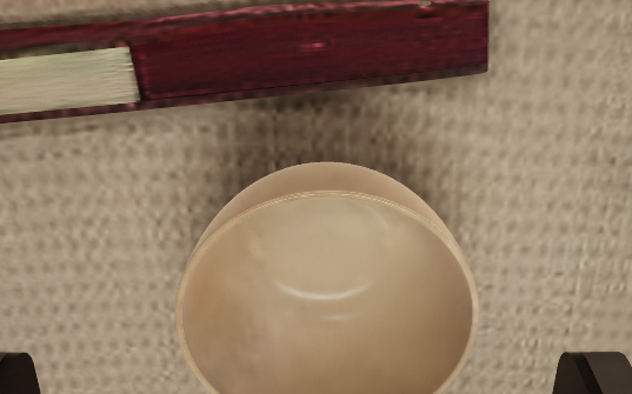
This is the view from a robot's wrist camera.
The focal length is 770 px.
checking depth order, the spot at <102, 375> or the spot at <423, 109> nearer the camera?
spot at <423, 109>
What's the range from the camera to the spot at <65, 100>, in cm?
30
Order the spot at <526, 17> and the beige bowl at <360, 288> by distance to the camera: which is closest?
spot at <526, 17>
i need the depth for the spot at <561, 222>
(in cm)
35
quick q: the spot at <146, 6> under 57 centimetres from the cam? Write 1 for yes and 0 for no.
1
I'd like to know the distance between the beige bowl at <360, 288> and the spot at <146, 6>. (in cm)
15
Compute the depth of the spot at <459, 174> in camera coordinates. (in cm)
34
